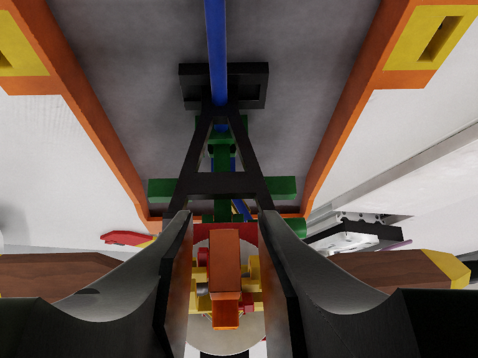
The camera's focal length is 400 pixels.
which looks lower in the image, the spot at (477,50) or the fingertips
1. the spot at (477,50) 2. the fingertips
2
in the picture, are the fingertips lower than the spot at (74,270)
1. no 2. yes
1
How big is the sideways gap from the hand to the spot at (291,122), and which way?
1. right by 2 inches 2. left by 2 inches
1
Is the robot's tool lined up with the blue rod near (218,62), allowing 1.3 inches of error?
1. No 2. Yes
2
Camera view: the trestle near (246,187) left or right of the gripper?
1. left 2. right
2
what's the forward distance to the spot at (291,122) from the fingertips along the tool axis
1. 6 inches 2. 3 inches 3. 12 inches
1
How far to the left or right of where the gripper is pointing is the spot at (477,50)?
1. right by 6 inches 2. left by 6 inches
1
